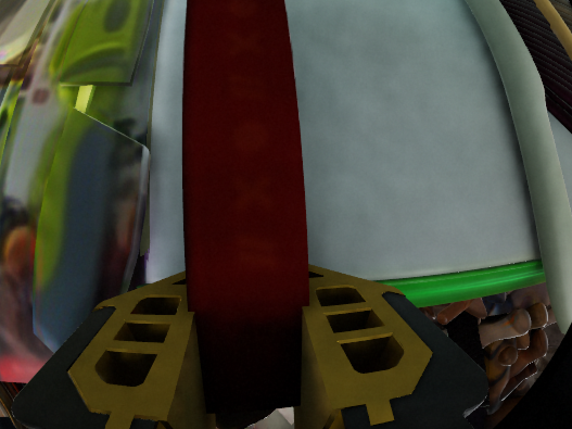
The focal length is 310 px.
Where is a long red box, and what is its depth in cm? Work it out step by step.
Pixel: (237, 349)
Edges: (182, 151), (301, 145)
Size in the image = √((301 - 182)² + (151 - 145)²) = 119 px
True size ≈ 2.7 cm
Depth = focal length · true size / size in the image = 310 · 2.7 / 119 = 7.0 cm
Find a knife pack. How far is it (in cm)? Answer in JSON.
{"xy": [55, 210], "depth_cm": 10.4}
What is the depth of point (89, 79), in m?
0.129
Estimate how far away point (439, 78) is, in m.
0.144
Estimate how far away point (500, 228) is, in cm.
11.9
